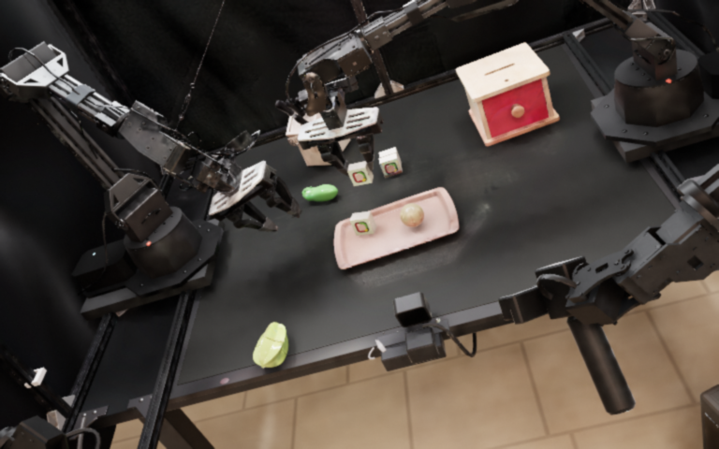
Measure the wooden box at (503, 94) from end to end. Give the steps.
Actual size ≈ 16.3 cm
Opposite edges: (470, 107), (546, 79)
Size in the image = √((546 − 470)² + (107 − 79)²) = 81 px
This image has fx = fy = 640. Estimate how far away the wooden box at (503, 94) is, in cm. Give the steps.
Distance = focal length × actual size / size in the image = 640 × 16.3 / 81 = 128.8 cm
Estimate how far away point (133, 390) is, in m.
1.071
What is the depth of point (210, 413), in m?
2.032
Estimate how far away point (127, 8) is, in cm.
141.7
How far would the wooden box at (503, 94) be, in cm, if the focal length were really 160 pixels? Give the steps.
Distance = focal length × actual size / size in the image = 160 × 16.3 / 81 = 32.2 cm
